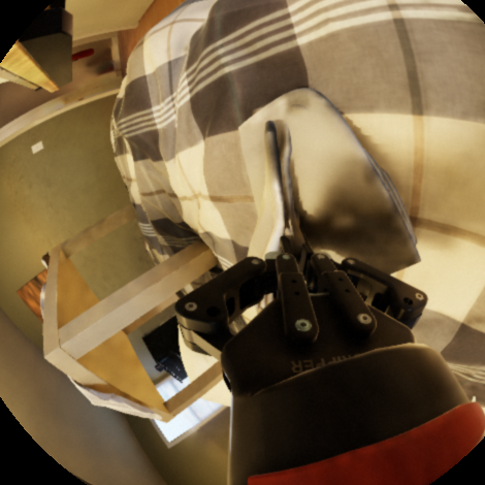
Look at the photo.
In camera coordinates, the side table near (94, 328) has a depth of 27.5 centimeters.
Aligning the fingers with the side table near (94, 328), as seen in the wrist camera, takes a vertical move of 19.7 centimeters down.
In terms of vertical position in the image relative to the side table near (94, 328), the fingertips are further up.
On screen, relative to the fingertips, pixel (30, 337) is lower.
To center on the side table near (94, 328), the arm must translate left.
